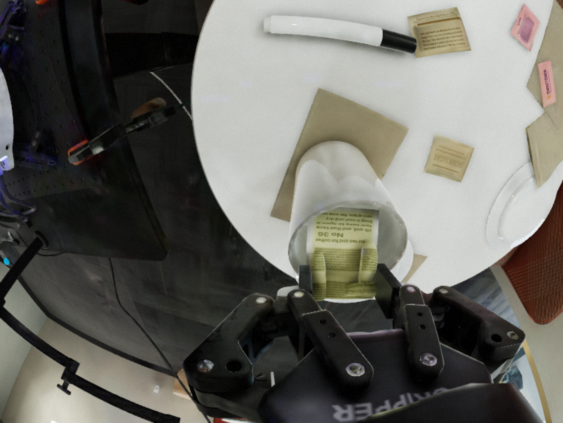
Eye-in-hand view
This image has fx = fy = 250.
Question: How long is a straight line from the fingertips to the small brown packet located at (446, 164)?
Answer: 20.7 cm

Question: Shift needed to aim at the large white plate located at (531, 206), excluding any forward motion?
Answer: 36.3 cm to the right and 3.4 cm up

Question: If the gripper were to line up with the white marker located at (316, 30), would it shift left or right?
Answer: left

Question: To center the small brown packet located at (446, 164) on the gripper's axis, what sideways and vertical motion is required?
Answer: 15.3 cm to the right and 8.3 cm up

